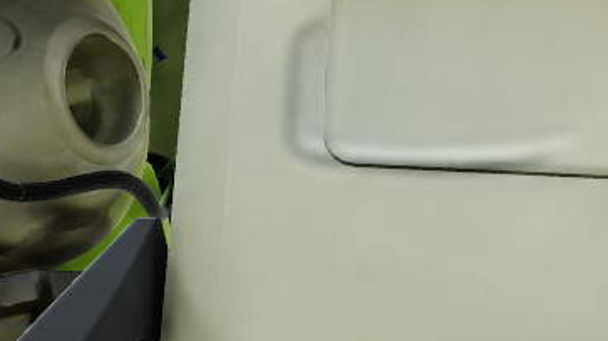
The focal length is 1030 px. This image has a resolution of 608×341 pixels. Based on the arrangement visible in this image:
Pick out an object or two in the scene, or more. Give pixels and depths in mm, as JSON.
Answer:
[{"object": "black cord", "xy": [106, 179], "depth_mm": 320}]

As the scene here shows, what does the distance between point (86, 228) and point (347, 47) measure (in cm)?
23.9

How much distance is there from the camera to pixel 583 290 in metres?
0.115

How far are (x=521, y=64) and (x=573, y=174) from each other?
0.014 metres

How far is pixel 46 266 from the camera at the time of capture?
34.2cm

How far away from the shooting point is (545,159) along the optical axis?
0.116m

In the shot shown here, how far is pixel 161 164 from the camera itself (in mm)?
488

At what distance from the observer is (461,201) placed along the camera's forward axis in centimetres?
11.8

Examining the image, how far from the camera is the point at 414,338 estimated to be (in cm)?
11.6

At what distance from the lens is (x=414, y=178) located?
11.9 centimetres

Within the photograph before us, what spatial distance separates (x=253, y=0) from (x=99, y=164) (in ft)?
0.691

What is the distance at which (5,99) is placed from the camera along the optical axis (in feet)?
1.014

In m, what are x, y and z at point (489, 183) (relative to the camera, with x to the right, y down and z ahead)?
(0.022, 0.001, 0.118)

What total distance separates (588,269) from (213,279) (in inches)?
1.69

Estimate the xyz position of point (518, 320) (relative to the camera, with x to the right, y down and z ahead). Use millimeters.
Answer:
(24, 17, 115)
